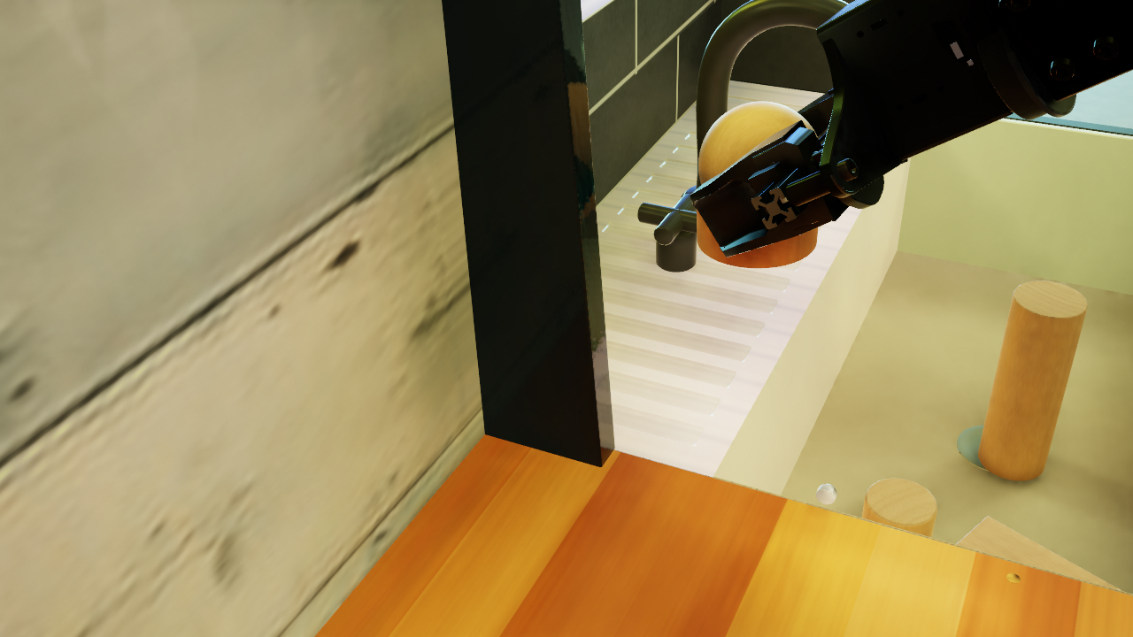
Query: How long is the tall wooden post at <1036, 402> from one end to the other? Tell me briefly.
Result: Around 9.3 cm, longest side.
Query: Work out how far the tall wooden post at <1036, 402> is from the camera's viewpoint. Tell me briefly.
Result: About 48.1 cm from the camera.
